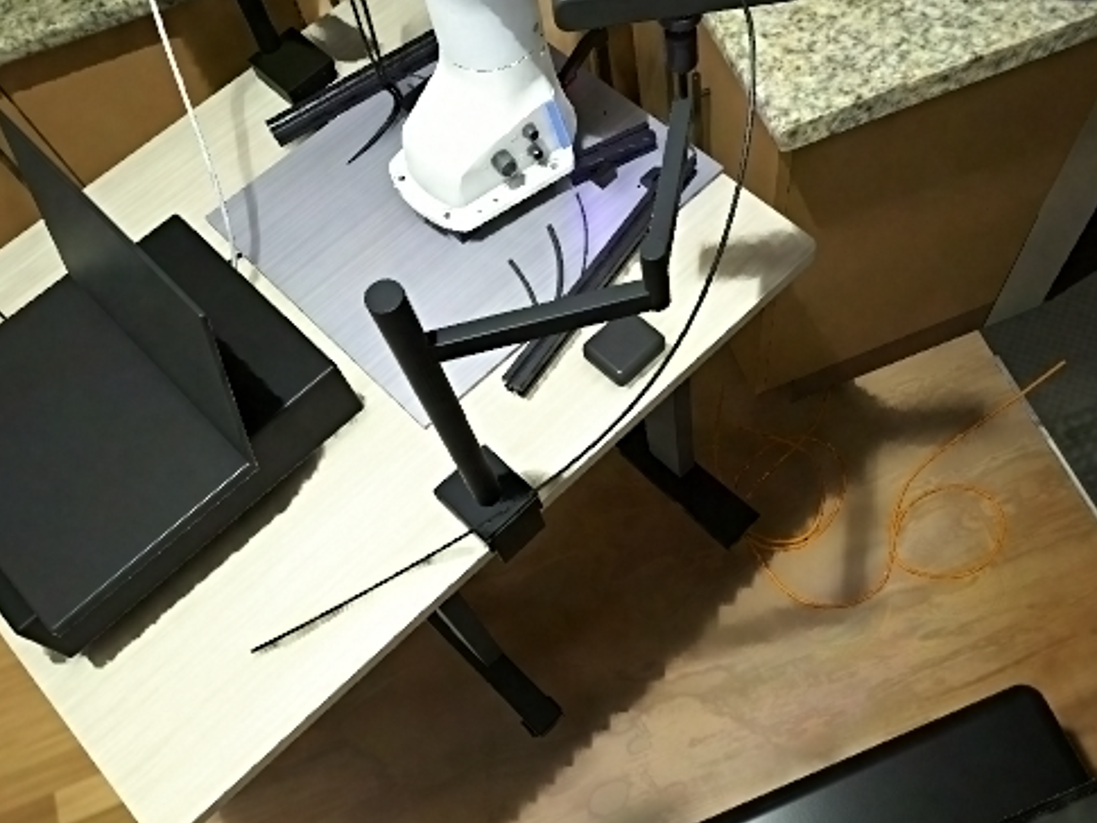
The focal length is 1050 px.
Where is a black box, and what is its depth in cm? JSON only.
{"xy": [50, 460], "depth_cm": 100.3}
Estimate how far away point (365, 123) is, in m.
1.277
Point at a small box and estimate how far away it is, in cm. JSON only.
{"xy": [611, 342], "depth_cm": 109.7}
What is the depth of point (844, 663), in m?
1.777
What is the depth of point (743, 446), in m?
1.955
